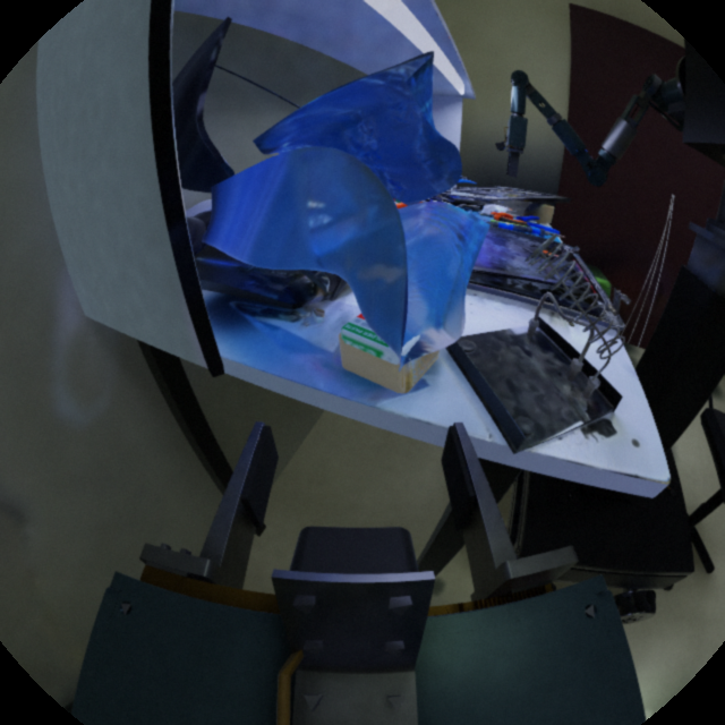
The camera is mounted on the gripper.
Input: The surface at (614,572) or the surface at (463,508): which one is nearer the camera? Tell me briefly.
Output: the surface at (463,508)
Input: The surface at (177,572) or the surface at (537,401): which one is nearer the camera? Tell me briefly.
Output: the surface at (177,572)
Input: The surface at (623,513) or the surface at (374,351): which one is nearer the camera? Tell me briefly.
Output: the surface at (374,351)
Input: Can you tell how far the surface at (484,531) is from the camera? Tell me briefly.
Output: Around 9.1 cm.
